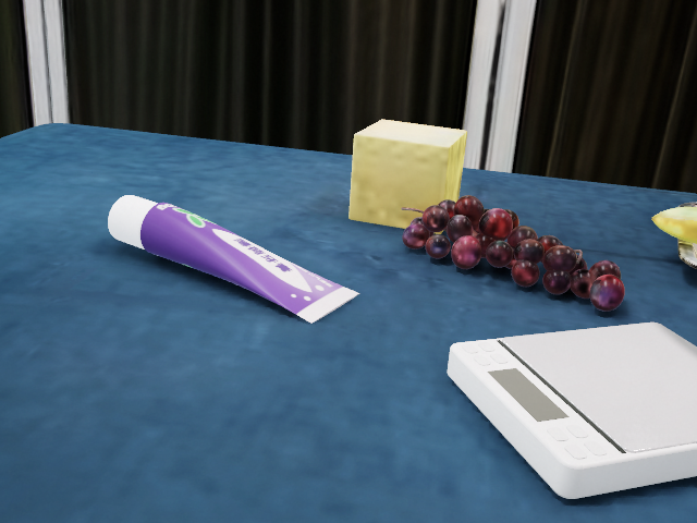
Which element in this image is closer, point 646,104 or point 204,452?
point 204,452

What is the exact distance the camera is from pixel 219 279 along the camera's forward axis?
479 mm

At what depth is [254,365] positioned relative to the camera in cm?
38.2

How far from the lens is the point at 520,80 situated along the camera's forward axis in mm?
914

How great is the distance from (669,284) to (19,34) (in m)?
0.792

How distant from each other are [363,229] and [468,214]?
0.087m

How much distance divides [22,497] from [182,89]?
75.1 cm

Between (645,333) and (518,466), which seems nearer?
(518,466)

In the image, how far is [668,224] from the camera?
548 mm

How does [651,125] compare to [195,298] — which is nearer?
[195,298]

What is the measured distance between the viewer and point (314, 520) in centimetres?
28.0

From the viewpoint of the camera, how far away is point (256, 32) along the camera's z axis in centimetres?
93.5

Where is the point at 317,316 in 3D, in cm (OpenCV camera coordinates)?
(-1.7, 3.0, 43.5)

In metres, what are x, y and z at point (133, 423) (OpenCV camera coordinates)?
(-0.089, 0.067, 0.329)

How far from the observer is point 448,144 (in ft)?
1.872

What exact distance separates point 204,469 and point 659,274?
0.364 metres

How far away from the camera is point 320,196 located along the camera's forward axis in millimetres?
659
